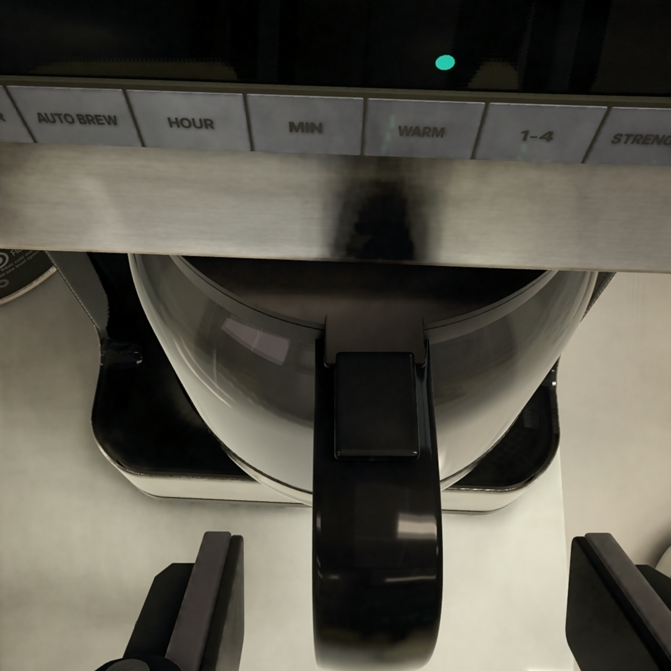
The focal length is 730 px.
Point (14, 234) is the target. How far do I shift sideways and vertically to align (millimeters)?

Left 71 mm and up 62 mm.

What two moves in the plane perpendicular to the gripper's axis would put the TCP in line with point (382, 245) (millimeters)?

Left 4 mm and up 60 mm.

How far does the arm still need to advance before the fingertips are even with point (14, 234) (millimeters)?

9 mm.

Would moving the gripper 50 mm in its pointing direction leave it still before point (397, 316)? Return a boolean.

False

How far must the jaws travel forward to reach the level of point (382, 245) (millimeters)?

6 mm.

